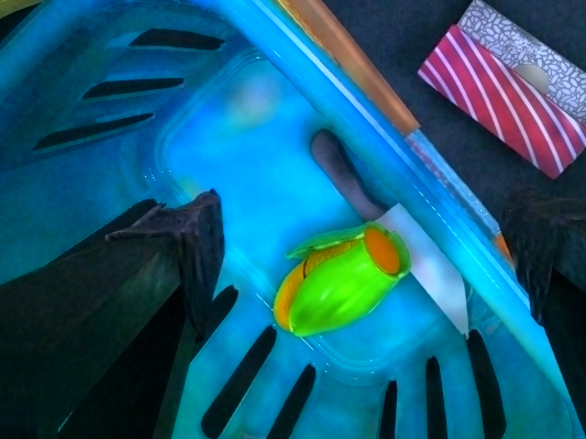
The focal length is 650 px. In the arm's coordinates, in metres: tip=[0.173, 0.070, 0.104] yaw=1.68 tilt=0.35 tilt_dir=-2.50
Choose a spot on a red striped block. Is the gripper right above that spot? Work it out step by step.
Red striped block: at (531, 113)
Spot straight below the gripper: (382, 156)
Offset right in the image ≈ 0.051 m
Offset up in the image ≈ -0.007 m (measured parallel to the ground, though from here the point appears above the landing spot)
Image right, in the arm's axes = (cos(yaw), sin(yaw)) = (cos(1.68), sin(1.68)) = (-0.109, 0.994)
Image up, in the arm's axes = (-sin(yaw), cos(yaw)) = (-0.994, -0.109)
Move = offset right * image right + offset up * image up = 0.051 * (-0.109, 0.994) + (-0.007) * (-0.994, -0.109) = (0.001, 0.051) m
New position = tip + move = (0.173, 0.070) + (0.001, 0.051) = (0.174, 0.121) m
Length of the move = sqrt(0.001^2 + 0.051^2) = 0.051 m
Lined up (within 0.02 m)? 0.051 >= 0.02, so no
